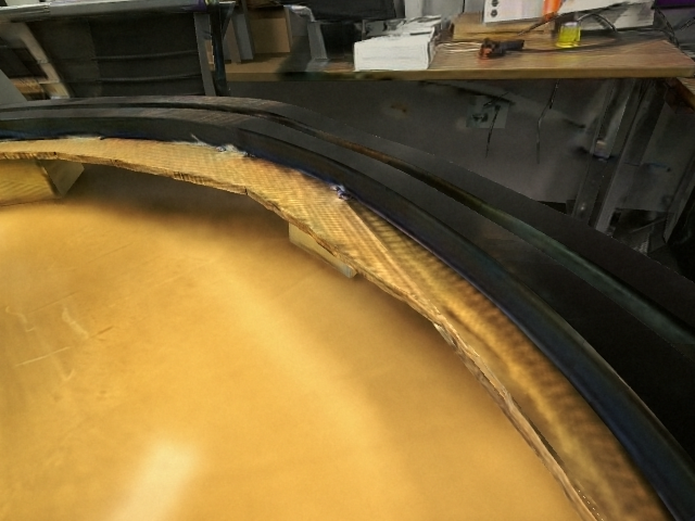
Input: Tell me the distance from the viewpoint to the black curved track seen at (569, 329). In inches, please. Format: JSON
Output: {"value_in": 4.9}
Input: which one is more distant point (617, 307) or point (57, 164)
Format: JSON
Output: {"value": "point (57, 164)"}
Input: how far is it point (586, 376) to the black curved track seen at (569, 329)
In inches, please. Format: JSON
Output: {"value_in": 0.6}
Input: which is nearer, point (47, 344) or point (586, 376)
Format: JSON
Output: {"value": "point (586, 376)"}
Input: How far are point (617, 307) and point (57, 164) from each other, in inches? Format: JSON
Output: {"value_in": 18.8}
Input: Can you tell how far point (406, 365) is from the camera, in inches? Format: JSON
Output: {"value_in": 8.1}
